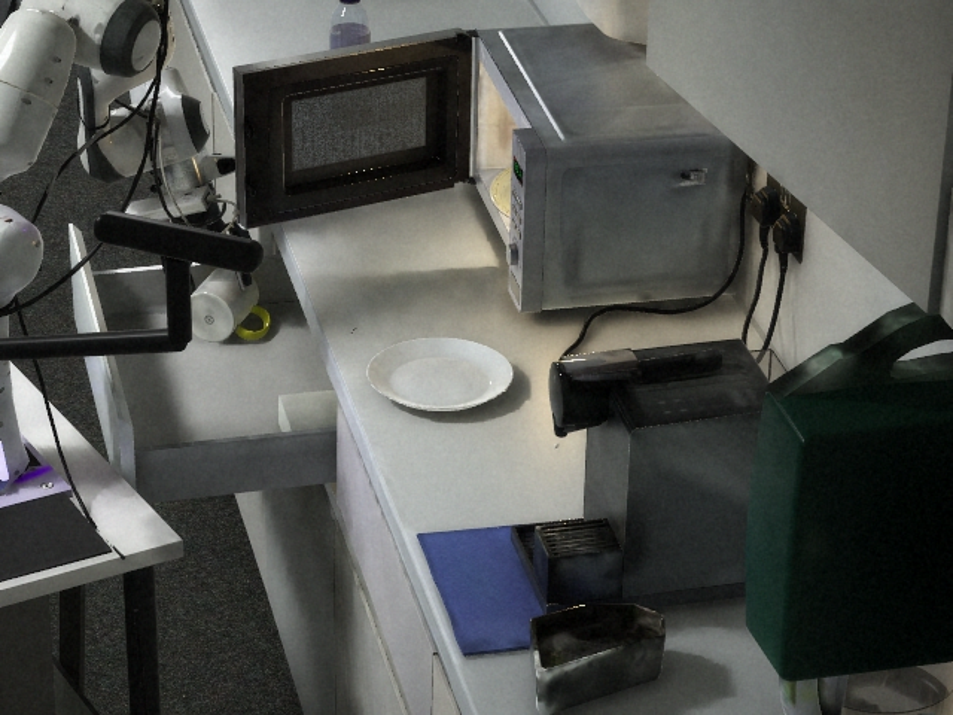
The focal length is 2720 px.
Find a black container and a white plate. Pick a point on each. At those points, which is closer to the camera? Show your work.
Black container: at (626, 650), depth ≈ 288.8 cm
White plate: at (411, 365), depth ≈ 352.8 cm
Comparison: 288.8 < 352.8
Closer: black container
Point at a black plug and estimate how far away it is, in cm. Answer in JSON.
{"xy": [783, 228], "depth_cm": 344.6}
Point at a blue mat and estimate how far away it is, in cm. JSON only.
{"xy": [460, 572], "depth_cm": 310.2}
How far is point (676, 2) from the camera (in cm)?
268.6
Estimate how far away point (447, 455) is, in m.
3.343
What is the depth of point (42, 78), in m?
3.372
